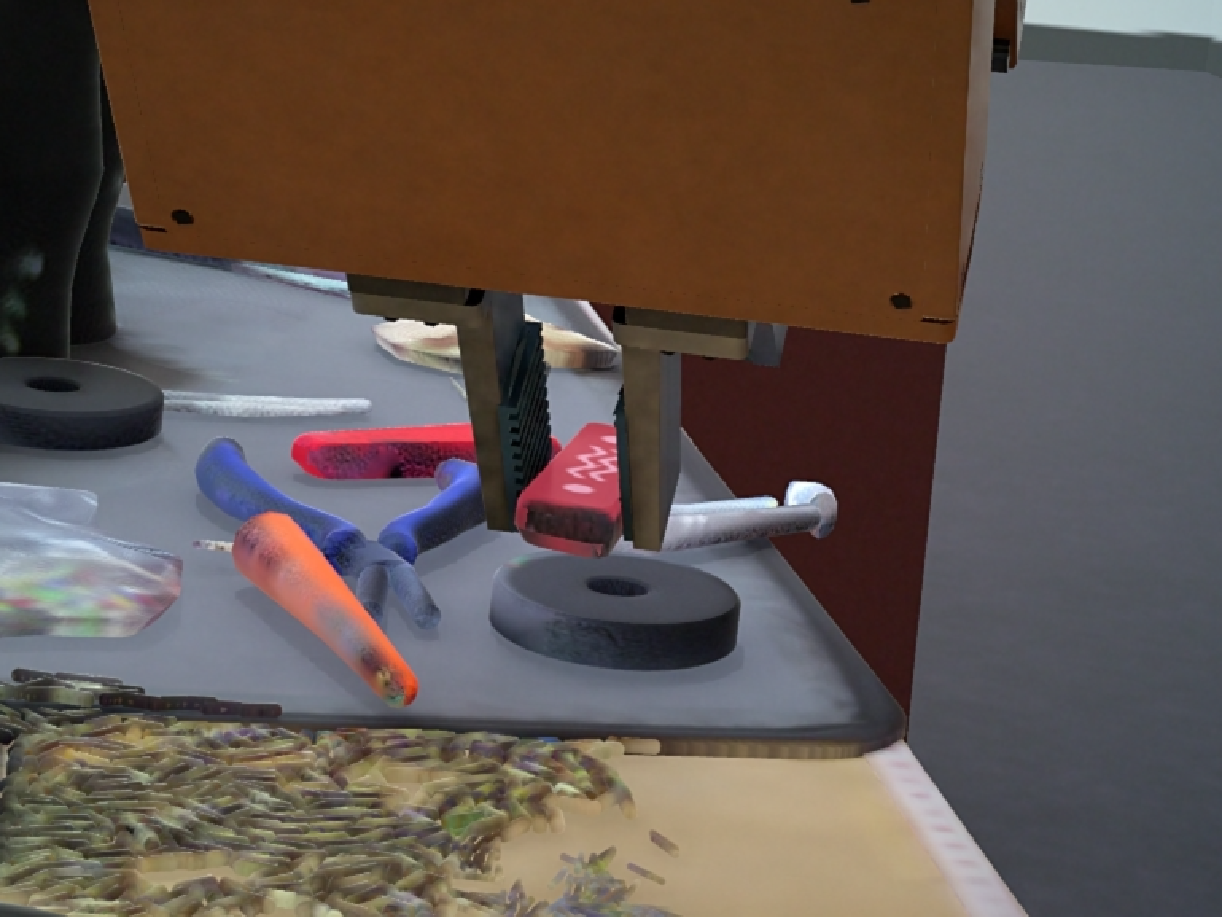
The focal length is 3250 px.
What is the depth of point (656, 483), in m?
0.67
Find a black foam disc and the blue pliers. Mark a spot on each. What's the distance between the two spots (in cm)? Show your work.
Black foam disc: at (653, 599), depth: about 81.5 cm
Blue pliers: at (350, 543), depth: about 84.2 cm
Gap in the image plane: about 7.9 cm
Depth gap = 84.2 - 81.5 = 2.7 cm
Straight-line distance = sqrt(gap in the image plane^2 + depth gap^2) = sqrt(7.9^2 + 2.7^2) = 8.3 cm
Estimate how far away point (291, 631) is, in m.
0.80
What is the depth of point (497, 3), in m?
0.56
